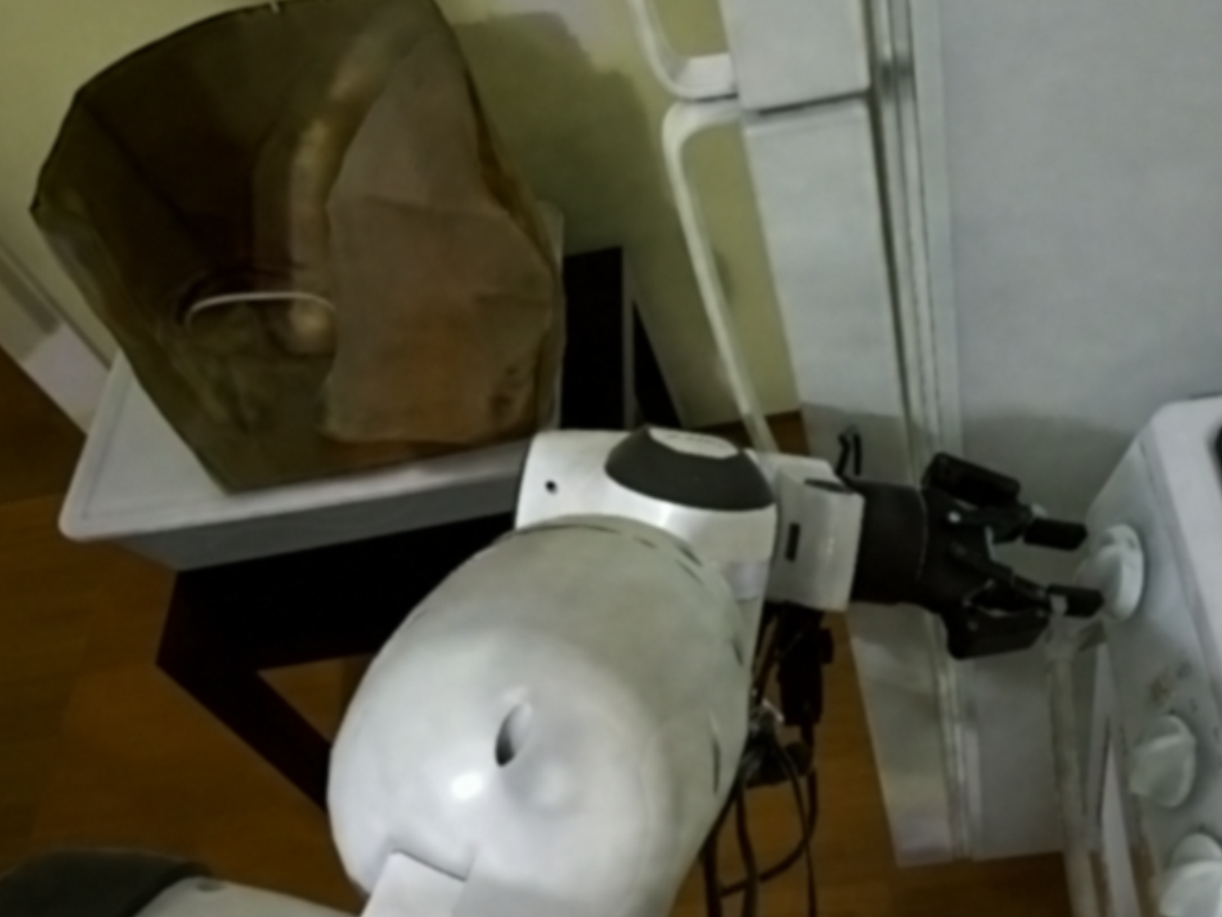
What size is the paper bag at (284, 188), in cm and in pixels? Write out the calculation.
Real size ≈ 47.9 cm
Edges: (177, 30), (464, 452)
Size in the image = √((464 - 177)² + (452 - 30)²) = 510 px
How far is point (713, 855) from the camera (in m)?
0.398
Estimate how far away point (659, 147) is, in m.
1.656
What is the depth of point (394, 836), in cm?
30.1
